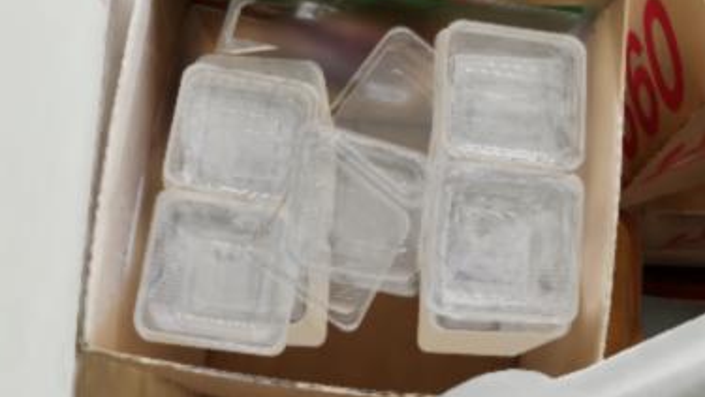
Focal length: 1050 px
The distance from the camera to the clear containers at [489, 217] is 727 millimeters.
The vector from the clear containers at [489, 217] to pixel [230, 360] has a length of 395 millimeters.
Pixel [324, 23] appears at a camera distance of 822 millimeters.
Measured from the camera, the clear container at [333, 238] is 656 millimeters away.
